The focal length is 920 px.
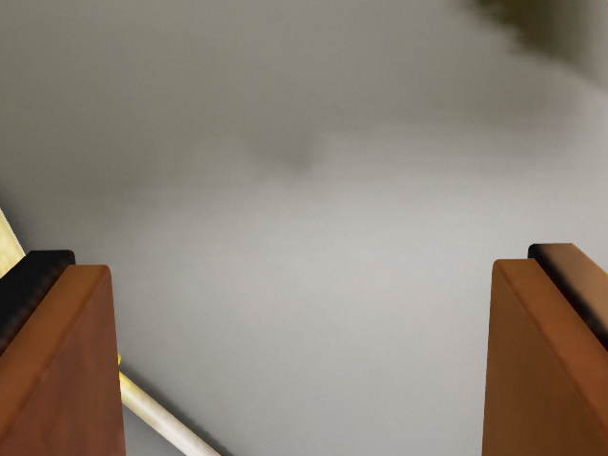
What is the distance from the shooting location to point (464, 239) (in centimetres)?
16.0

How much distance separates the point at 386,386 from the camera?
0.168m

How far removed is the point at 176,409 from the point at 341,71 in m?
0.067

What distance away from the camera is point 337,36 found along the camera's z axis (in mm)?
144

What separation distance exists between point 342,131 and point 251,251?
2.5cm

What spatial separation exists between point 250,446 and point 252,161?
55 millimetres

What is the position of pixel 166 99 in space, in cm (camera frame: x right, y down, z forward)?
(-2.2, -2.0, 14.4)

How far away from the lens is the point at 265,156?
5.89 inches

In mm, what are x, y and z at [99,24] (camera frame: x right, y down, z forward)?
(-31, -31, 139)

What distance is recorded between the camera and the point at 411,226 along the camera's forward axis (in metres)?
0.157

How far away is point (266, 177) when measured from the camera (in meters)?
0.151

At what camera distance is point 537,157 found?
0.511ft

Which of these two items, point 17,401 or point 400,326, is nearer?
point 17,401

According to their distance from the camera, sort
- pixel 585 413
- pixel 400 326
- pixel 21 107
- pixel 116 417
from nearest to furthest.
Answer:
pixel 585 413
pixel 116 417
pixel 21 107
pixel 400 326

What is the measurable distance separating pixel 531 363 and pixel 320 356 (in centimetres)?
10.8

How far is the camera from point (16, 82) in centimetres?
14.0

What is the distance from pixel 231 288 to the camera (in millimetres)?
157

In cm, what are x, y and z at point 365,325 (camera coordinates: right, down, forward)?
(1.1, 1.8, 16.3)

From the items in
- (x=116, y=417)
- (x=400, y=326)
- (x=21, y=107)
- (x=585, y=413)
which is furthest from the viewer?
(x=400, y=326)

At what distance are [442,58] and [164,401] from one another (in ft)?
0.252

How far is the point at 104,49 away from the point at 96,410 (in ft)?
0.287

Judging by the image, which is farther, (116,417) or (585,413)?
(116,417)

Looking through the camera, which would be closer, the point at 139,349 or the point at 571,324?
the point at 571,324
